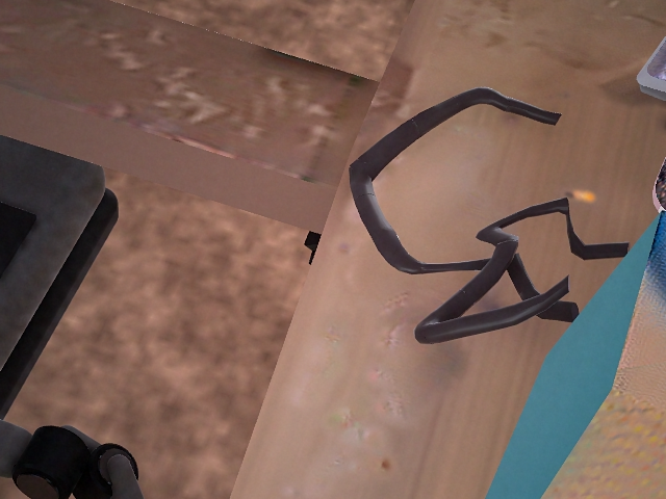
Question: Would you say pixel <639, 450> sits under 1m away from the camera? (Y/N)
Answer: Y

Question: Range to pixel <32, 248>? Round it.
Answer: 1.6m

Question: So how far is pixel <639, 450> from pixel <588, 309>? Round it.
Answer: 0.1m

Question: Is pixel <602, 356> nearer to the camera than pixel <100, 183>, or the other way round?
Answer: pixel <602, 356>

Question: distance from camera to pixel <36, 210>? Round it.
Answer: 1.6m

